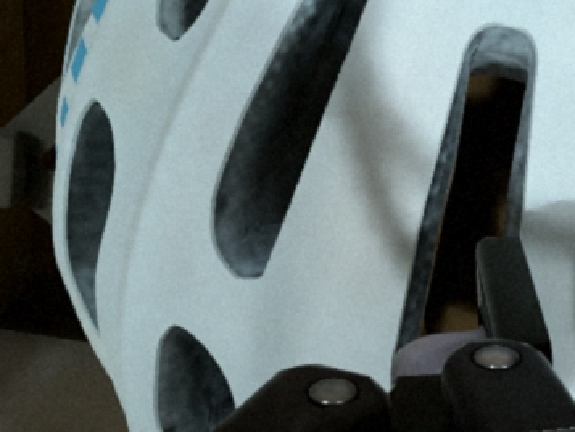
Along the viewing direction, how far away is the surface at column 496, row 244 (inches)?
6

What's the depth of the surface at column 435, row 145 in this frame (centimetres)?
20

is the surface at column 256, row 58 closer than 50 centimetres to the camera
Yes

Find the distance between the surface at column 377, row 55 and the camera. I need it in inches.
8

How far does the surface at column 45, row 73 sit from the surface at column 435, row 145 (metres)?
0.96

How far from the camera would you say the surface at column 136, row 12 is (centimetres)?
23

